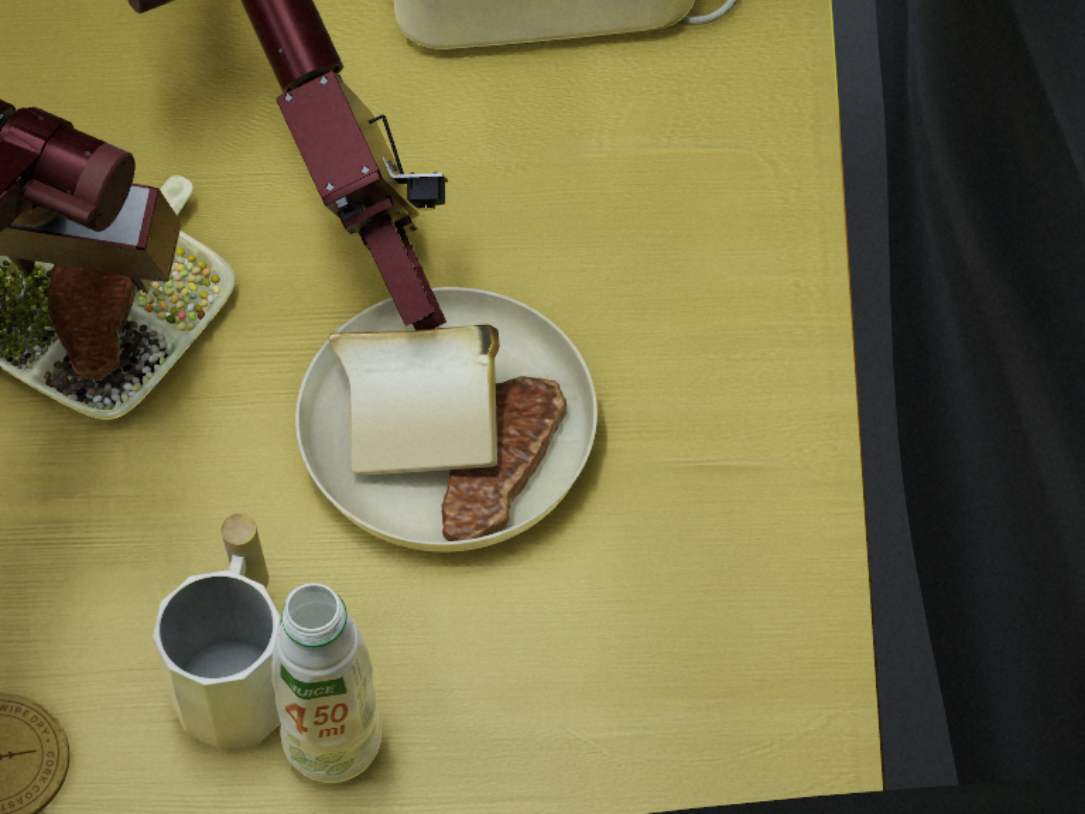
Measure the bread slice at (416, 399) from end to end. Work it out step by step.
Physical size ≈ 10.5 cm
Edge pixels: (350, 404), (495, 395)
Size in the image = √((495 − 350)² + (404 − 395)²) = 145 px
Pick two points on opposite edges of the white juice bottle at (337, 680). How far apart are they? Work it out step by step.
Physical size ≈ 6.4 cm
Edge pixels: (274, 690), (372, 676)
Size in the image = √((372 − 274)² + (690 − 676)²) = 99 px
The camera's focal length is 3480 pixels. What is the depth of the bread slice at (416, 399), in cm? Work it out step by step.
Distance = focal length × physical size / size in the image = 3480 × 10.5 / 145 = 252.0 cm
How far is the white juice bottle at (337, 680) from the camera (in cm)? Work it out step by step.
Distance = focal length × physical size / size in the image = 3480 × 6.4 / 99 = 225.0 cm
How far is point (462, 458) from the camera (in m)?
2.399
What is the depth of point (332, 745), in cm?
226.5
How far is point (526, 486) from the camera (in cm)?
242.7
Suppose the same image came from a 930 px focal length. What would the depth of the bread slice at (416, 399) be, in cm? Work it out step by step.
Distance = focal length × physical size / size in the image = 930 × 10.5 / 145 = 67.3 cm
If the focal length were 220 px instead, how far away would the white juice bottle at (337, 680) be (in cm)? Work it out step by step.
Distance = focal length × physical size / size in the image = 220 × 6.4 / 99 = 14.2 cm
